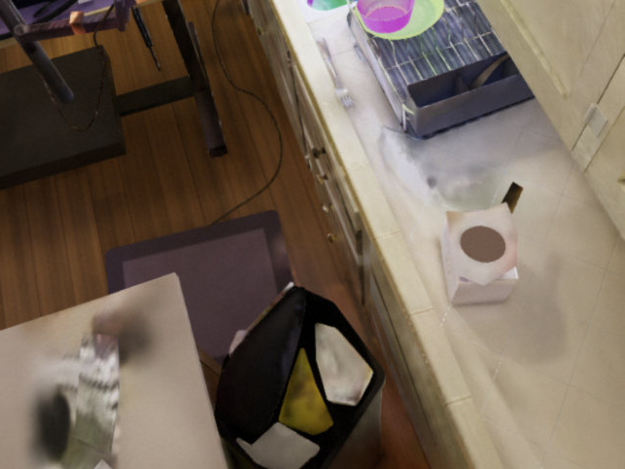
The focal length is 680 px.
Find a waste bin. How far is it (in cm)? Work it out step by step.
Pixel: (313, 380)
Edges: (238, 459), (375, 358)
Size in pixels = √((375 - 238)² + (459 - 358)²) = 170 px
Actual size ≈ 38.4 cm
Distance = focal length · actual size / size in pixels = 680 · 38.4 / 170 = 153.6 cm
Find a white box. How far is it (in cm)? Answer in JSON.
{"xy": [482, 239], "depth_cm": 112.4}
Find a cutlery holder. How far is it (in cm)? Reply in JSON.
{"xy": [506, 89], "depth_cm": 127.3}
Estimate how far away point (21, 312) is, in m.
2.33
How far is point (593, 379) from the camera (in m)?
1.13
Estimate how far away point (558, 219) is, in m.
1.27
